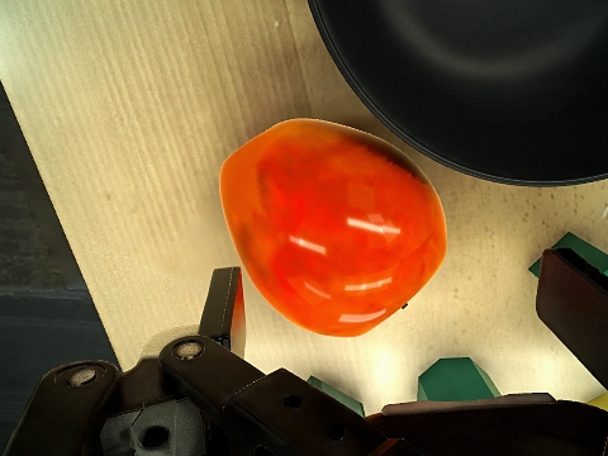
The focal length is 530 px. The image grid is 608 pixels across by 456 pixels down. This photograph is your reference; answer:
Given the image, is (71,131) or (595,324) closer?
(595,324)

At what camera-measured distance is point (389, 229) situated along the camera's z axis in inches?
6.78

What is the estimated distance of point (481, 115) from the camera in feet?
0.703

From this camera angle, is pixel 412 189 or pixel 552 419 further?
pixel 412 189

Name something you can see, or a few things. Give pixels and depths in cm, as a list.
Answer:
- fruit [336,190]: 17.4 cm

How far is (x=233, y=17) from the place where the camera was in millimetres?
218

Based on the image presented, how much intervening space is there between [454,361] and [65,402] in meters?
0.217

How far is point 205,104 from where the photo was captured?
22.8cm

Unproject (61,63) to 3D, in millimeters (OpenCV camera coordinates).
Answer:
(-100, -68, 221)

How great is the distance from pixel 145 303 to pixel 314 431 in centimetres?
19.6

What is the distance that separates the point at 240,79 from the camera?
22.6 centimetres

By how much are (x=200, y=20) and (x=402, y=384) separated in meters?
0.200

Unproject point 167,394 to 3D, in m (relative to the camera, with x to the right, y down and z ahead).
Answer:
(-0.025, 0.031, 0.098)

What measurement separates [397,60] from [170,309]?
155 mm

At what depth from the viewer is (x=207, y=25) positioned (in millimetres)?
219

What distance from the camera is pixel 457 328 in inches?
10.53

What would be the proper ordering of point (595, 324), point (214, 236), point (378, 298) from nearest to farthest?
point (595, 324)
point (378, 298)
point (214, 236)

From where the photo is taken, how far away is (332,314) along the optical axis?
0.181 m
